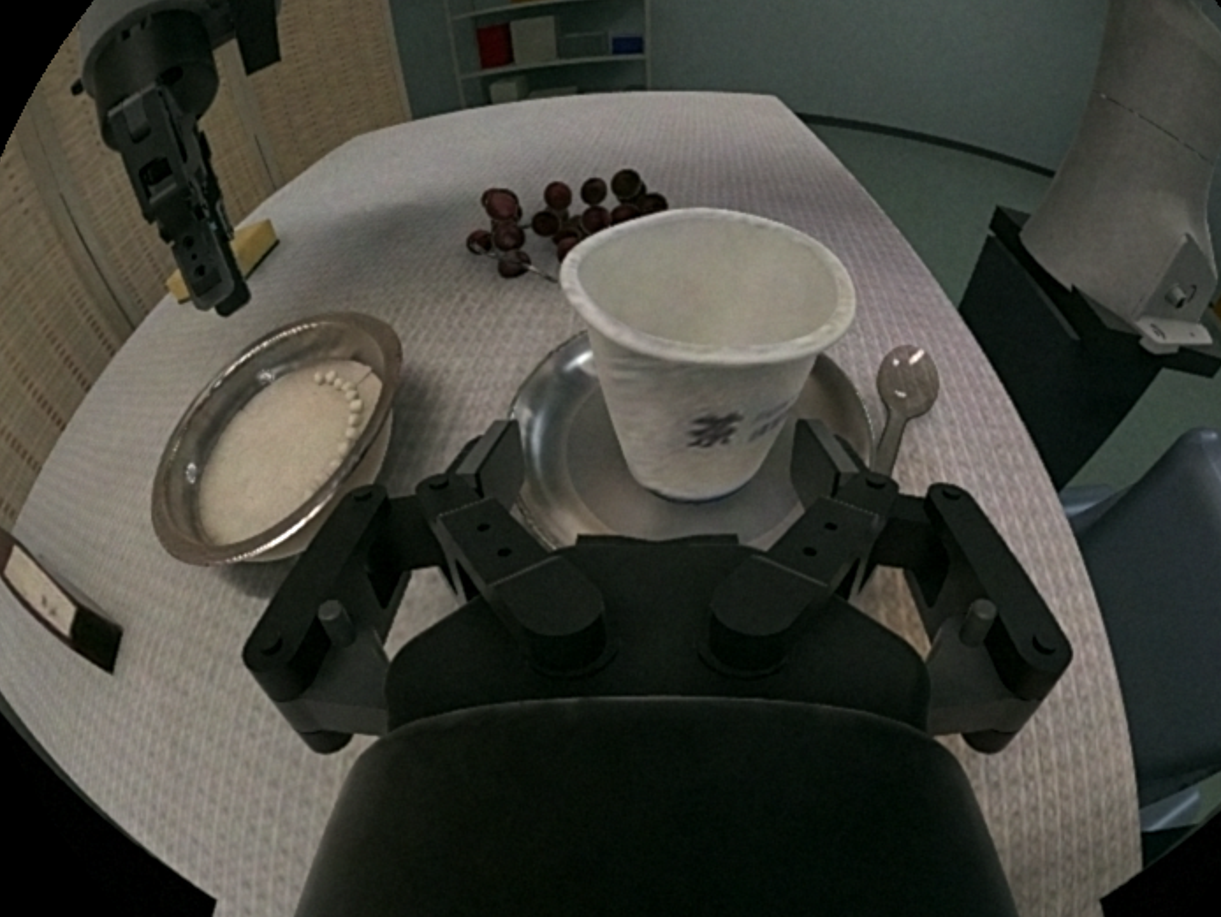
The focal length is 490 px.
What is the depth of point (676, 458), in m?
0.15
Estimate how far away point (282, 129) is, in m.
0.64
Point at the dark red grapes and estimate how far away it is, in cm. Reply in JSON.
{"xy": [504, 201], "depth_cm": 25.7}
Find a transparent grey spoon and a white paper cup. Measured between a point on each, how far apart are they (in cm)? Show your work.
Transparent grey spoon: at (919, 391), depth ≈ 20.5 cm
White paper cup: at (704, 391), depth ≈ 11.7 cm
Gap across the image ≈ 11.1 cm
Depth gap = 20.5 - 11.7 = 8.8 cm
Total distance = √(gap across the image² + depth gap²) = √(11.1² + 8.8²) = 14.2 cm
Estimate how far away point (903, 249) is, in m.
0.30
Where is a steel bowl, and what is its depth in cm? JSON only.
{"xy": [219, 391], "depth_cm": 17.5}
